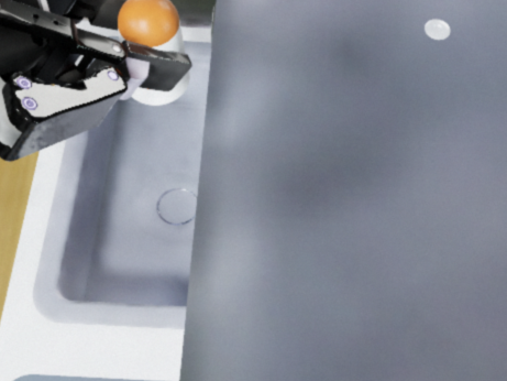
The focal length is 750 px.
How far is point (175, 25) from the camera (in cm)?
35.1
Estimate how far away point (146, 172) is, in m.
0.67
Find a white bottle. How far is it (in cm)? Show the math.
Position in the image: (156, 25)
Endpoints: (118, 16), (180, 24)
Apparent span = sqrt((180 - 118)^2 + (24 - 16)^2) = 63 px
Actual span: about 2.8 cm
Depth = focal length * actual span / apparent span = 750 * 2.8 / 63 = 33.3 cm
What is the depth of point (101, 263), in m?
0.63
